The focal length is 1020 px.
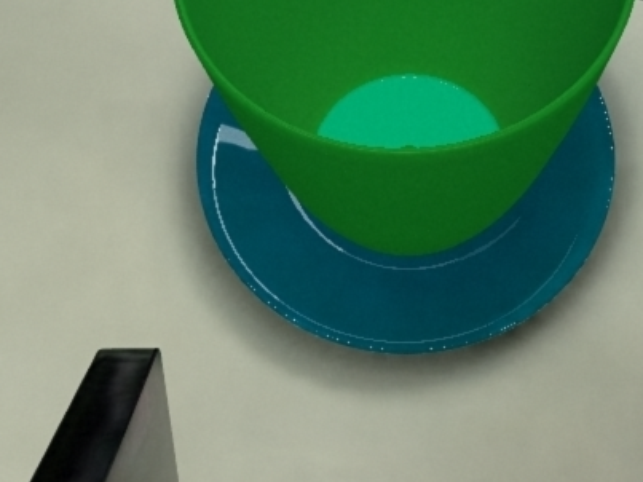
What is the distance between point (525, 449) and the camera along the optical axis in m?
0.222

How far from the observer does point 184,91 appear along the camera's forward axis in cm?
26.0

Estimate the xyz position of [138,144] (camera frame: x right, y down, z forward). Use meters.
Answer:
(-0.045, -0.024, 0.256)

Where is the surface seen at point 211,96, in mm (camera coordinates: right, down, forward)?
(-26, -35, 247)

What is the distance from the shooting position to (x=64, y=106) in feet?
0.857

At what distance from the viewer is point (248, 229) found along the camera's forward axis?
0.778 feet

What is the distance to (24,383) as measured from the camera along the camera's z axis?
23.6cm

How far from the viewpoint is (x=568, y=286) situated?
0.234 metres

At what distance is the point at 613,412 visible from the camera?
22.3cm

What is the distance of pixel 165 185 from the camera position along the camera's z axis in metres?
0.251

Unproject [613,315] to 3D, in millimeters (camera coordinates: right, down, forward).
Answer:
(67, 17, 231)

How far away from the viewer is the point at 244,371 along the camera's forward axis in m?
0.233

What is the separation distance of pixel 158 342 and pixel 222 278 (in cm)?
2.0
